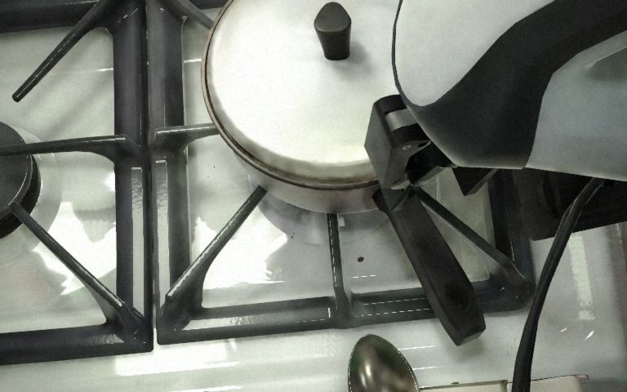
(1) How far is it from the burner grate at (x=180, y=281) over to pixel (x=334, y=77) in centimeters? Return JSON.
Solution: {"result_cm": 15}
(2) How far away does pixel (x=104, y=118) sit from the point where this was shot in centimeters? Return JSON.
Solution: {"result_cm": 119}
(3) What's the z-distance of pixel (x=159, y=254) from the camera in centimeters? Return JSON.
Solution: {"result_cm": 110}
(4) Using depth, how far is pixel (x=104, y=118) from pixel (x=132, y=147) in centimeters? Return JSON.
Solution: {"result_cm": 8}
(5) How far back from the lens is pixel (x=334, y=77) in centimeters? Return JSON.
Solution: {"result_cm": 104}
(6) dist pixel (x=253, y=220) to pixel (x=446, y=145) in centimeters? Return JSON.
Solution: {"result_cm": 46}
